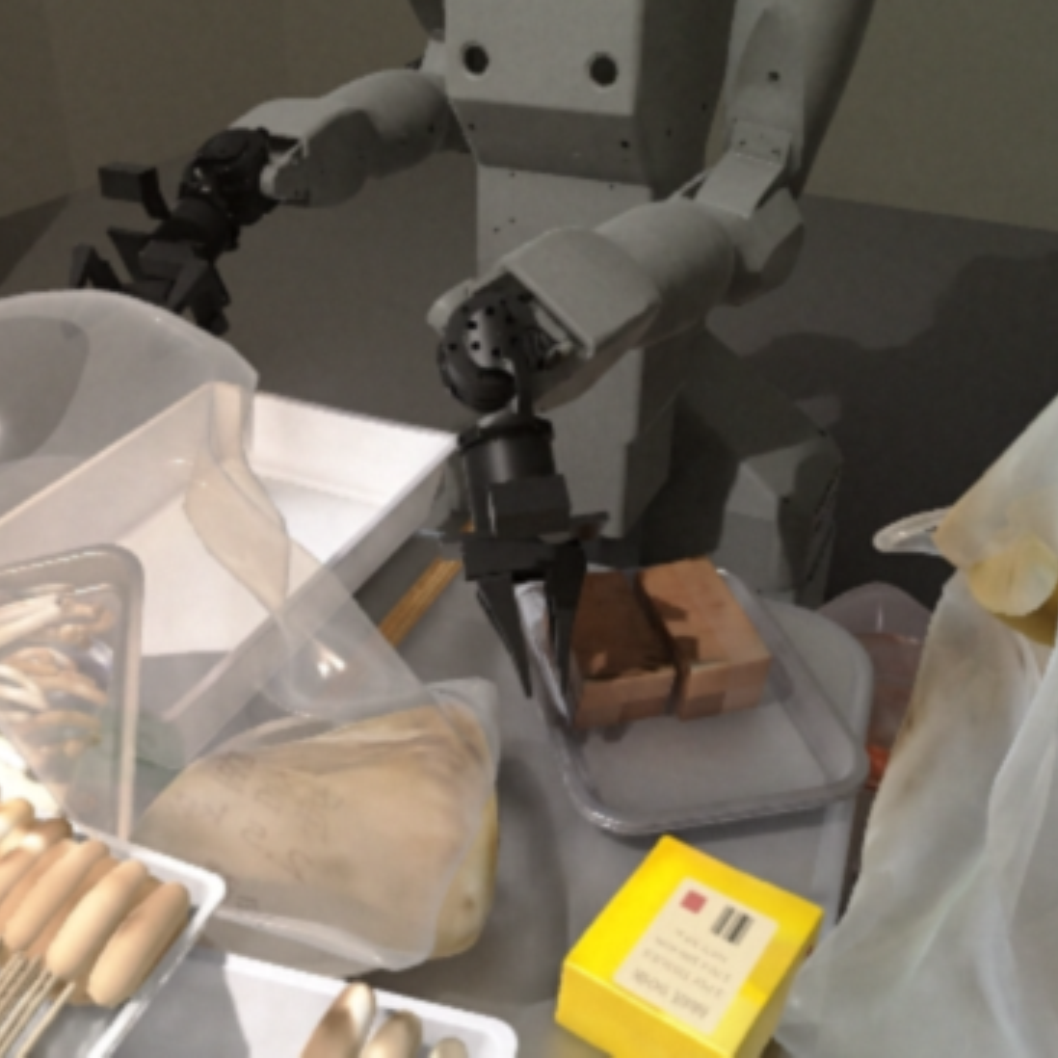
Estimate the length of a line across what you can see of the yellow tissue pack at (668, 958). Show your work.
Actual span ≈ 9.7 cm
Edge pixels: (593, 922), (780, 1012)
Span in the image = √((780 − 593)² + (1012 − 922)²) = 208 px
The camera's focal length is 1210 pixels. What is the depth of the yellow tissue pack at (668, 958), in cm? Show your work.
Distance = focal length × actual span / span in the image = 1210 × 9.7 / 208 = 56.4 cm
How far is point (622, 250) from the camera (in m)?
0.873
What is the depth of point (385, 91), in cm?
124.0
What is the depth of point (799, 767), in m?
0.751
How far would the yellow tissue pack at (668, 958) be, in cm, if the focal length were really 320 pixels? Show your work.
Distance = focal length × actual span / span in the image = 320 × 9.7 / 208 = 14.9 cm
